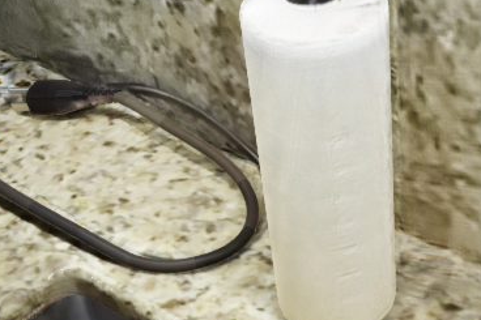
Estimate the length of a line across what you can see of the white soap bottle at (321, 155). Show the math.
Physical size ~ 5.9 cm
Edges: (259, 159), (391, 151)
Size in the image = sqrt((391 - 259)**2 + (159 - 151)**2) = 132 px
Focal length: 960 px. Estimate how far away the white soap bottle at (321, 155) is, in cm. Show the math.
Depth = focal length * physical size / size in the image = 960 * 5.9 / 132 = 42.9 cm
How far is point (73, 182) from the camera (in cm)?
57.9
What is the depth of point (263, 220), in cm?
54.5
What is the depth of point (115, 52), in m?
0.614
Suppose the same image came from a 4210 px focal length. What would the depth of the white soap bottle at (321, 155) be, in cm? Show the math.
Depth = focal length * physical size / size in the image = 4210 * 5.9 / 132 = 188.2 cm
